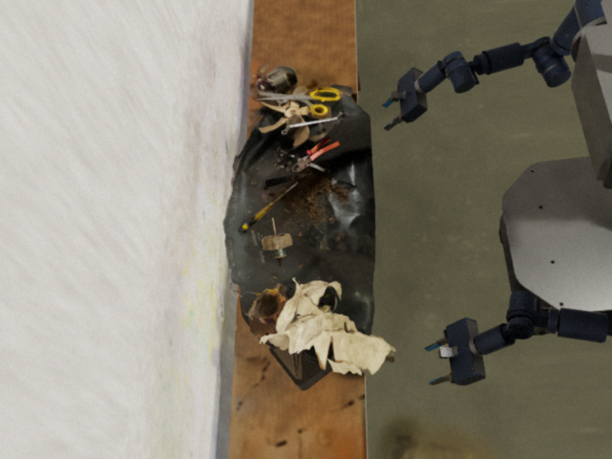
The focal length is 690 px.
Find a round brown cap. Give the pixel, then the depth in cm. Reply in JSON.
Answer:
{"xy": [280, 241], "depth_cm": 205.3}

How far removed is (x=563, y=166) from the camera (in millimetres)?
2249

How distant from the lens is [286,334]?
5.989ft

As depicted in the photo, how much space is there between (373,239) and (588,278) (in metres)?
0.652

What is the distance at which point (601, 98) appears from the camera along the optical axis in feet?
4.922

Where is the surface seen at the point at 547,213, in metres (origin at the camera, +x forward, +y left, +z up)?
(2.179, -0.765, 0.049)

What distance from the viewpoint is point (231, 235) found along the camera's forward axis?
7.157 ft

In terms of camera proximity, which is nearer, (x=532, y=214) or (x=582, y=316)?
(x=582, y=316)

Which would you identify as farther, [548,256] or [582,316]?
[548,256]

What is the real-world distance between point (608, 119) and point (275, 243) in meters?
0.979

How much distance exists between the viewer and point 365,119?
2.315m

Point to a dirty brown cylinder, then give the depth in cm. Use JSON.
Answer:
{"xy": [264, 304], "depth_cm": 196.7}

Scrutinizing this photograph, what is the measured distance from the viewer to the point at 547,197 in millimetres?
2207

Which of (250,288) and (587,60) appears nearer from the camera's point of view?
(587,60)

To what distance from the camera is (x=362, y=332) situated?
1.954 meters

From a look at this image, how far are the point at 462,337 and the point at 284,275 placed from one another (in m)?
0.574

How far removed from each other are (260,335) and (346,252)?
36.6cm

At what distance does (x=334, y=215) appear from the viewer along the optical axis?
2154mm

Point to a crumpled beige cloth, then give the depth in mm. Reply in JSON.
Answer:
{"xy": [333, 326], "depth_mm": 1850}

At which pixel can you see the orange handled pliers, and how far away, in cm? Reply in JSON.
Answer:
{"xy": [302, 164], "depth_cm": 225.1}

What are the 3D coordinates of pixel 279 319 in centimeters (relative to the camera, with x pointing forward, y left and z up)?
(192.6, 7.5, -25.2)
